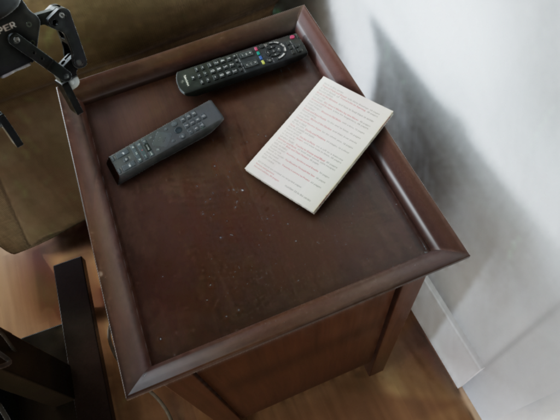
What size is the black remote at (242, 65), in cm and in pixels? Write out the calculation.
Actual span ≈ 21.0 cm
Opposite edges: (178, 86), (304, 45)
Span in the image = sqrt((304 - 178)^2 + (86 - 45)^2) = 133 px
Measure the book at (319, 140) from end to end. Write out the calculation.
Actual span ≈ 18.8 cm
Opposite edges: (278, 192), (357, 93)
Span in the image = sqrt((357 - 278)^2 + (192 - 93)^2) = 127 px
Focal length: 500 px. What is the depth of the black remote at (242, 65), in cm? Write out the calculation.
Distance = focal length * actual span / span in the image = 500 * 21.0 / 133 = 78.9 cm
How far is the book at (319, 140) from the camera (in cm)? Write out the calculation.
Distance = focal length * actual span / span in the image = 500 * 18.8 / 127 = 74.0 cm
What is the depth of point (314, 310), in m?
0.586
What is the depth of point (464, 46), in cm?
65.8
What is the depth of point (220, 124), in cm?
76.6
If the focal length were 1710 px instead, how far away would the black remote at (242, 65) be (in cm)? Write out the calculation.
Distance = focal length * actual span / span in the image = 1710 * 21.0 / 133 = 270.0 cm
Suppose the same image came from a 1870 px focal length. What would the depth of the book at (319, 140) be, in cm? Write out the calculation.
Distance = focal length * actual span / span in the image = 1870 * 18.8 / 127 = 276.8 cm
